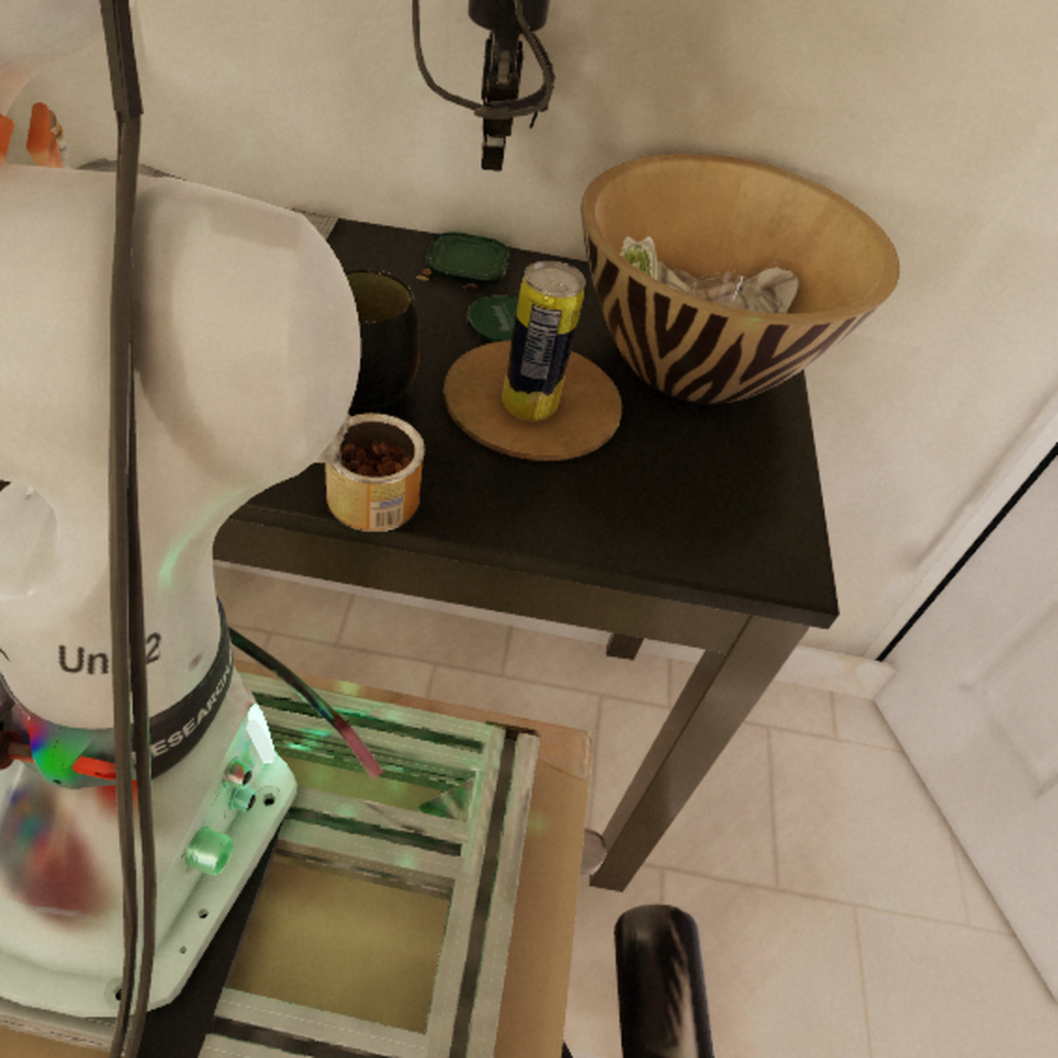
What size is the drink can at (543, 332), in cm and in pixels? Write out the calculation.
Real span ≈ 14.7 cm
Opposite edges: (526, 419), (558, 261)
Apparent span = √((558 − 526)² + (419 − 261)²) = 161 px
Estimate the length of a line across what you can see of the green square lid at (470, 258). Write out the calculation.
Real span ≈ 9.7 cm
Opposite edges: (427, 251), (507, 264)
Apparent span = √((507 − 427)² + (264 − 251)²) = 81 px
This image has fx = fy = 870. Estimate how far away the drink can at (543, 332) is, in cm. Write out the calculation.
Depth = focal length × real span / apparent span = 870 × 14.7 / 161 = 79.4 cm
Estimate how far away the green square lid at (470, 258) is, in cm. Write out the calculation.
Depth = focal length × real span / apparent span = 870 × 9.7 / 81 = 104.2 cm
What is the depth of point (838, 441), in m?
1.208
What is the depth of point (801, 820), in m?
1.452
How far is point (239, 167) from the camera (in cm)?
105.9
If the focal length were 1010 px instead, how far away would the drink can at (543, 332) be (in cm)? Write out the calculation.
Depth = focal length × real span / apparent span = 1010 × 14.7 / 161 = 92.2 cm
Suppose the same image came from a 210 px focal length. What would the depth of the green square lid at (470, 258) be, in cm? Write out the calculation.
Depth = focal length × real span / apparent span = 210 × 9.7 / 81 = 25.1 cm
